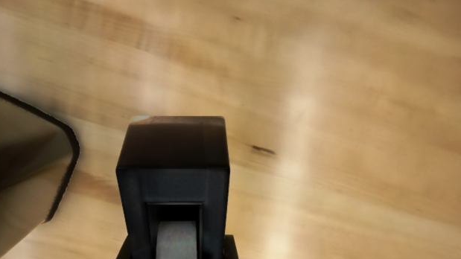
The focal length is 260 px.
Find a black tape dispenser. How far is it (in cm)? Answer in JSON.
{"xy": [178, 174], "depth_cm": 10.8}
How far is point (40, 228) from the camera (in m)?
0.28
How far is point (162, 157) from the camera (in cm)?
11.5
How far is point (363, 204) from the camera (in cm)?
28.1
